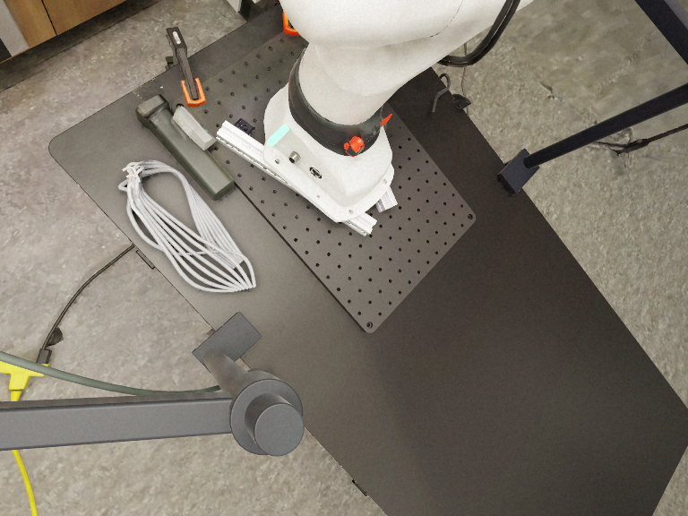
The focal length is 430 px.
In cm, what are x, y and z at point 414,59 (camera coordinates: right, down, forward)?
(7.0, -19.7, 43.0)

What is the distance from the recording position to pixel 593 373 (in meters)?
0.862

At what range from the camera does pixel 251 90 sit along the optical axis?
67.1cm

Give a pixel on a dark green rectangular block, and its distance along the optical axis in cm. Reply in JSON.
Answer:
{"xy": [205, 173], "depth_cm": 60.9}

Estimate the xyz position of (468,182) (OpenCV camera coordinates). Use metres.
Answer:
(0.235, -0.142, 0.813)

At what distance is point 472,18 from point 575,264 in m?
0.669

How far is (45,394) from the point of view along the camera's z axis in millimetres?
1152

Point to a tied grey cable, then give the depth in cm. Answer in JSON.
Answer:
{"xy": [205, 221], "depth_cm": 62.5}

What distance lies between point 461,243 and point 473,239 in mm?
27

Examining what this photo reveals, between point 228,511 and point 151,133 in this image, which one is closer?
point 151,133

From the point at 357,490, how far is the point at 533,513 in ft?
2.553

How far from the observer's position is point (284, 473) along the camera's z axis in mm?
1346

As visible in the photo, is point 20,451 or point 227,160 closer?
point 227,160

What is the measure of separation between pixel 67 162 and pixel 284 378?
422 mm

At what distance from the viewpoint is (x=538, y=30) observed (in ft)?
6.549

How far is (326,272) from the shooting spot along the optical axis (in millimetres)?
675

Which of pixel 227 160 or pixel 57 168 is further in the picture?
pixel 57 168

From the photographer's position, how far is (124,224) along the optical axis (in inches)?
23.41

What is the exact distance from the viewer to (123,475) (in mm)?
1192
